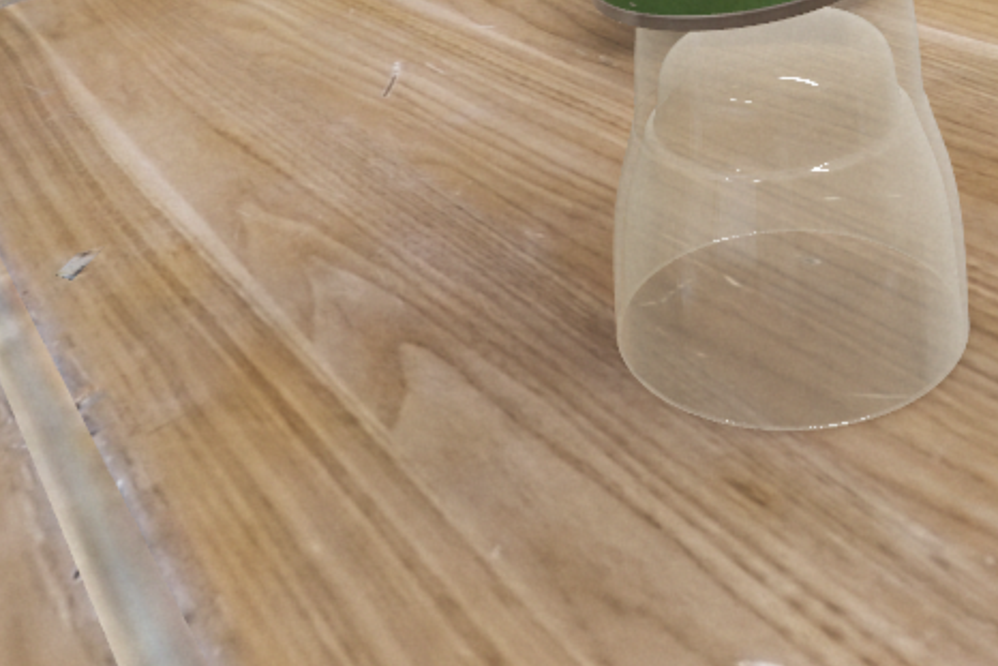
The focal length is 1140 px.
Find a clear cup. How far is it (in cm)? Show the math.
Position in the image: (784, 270)
Opposite edges: (615, 227), (948, 159)
Apparent span = sqrt((948 - 615)^2 + (227 - 159)^2) = 340 px
Real span ≈ 8.0 cm
Distance from the camera = focal length * real span / apparent span = 1140 * 8.0 / 340 = 26.8 cm
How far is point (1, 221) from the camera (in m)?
0.491
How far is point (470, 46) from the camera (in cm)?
54.0
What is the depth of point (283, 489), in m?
0.308
